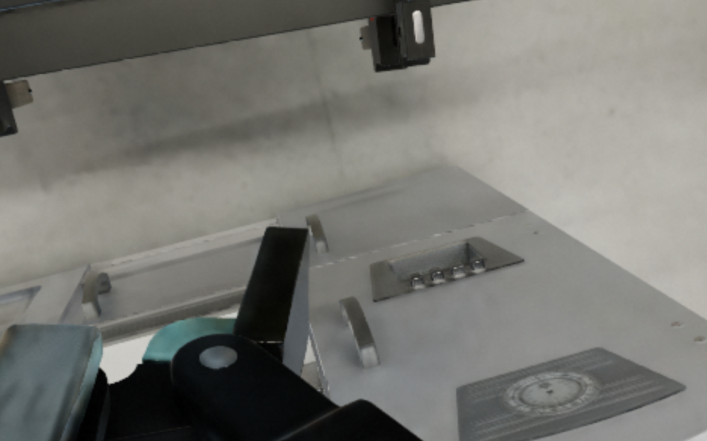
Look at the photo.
Input: Looking at this photo, what's the depth of the black clamp at (416, 46) in meters? No need to be exact.
Output: Estimated at 0.54 m.
Input: Please estimate how far the surface at (447, 419) lies from the black clamp at (416, 46). Use meters. No need to be exact.
Output: Somewhere around 0.22 m.
Input: Can you tell how far the surface at (340, 135) is from the camera in meters? No need to be exact.
Output: 1.31 m or so.
Input: Let me know the depth of the surface at (395, 189). Use meters. No need to be exact.
Output: Its depth is about 1.25 m.
